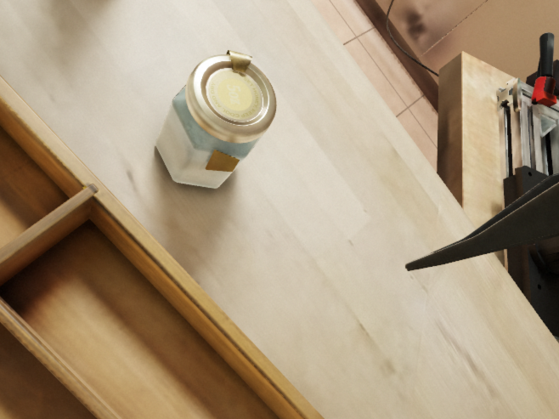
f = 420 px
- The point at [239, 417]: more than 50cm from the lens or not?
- No.
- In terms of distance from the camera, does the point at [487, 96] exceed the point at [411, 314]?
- Yes.
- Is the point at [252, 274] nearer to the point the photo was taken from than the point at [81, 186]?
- No.
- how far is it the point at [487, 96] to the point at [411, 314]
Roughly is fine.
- 43cm.
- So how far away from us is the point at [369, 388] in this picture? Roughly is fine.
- 30cm.
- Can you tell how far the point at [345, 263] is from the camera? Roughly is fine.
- 32cm.
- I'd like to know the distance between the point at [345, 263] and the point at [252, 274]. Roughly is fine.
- 8cm.
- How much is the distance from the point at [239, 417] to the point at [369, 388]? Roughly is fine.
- 10cm.
